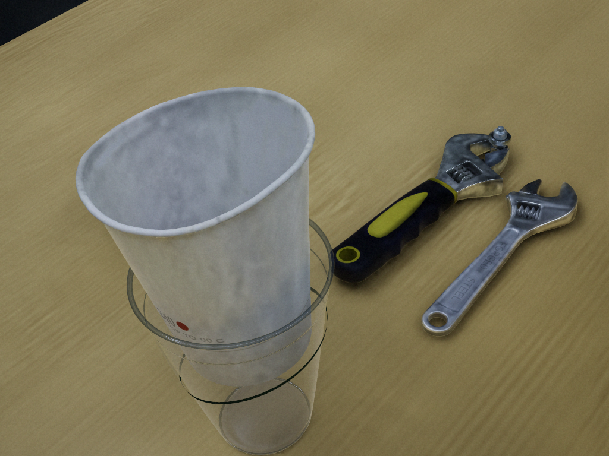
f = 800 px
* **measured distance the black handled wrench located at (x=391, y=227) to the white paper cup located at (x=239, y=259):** 8.3 inches
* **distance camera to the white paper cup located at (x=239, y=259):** 11.5 inches
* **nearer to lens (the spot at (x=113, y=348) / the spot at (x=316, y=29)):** the spot at (x=113, y=348)
